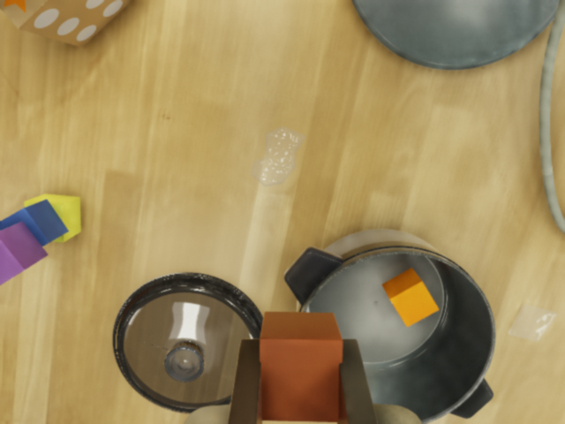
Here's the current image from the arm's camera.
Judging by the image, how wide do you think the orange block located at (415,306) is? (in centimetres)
2.5 centimeters.
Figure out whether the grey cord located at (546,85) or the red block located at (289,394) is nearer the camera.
The red block.
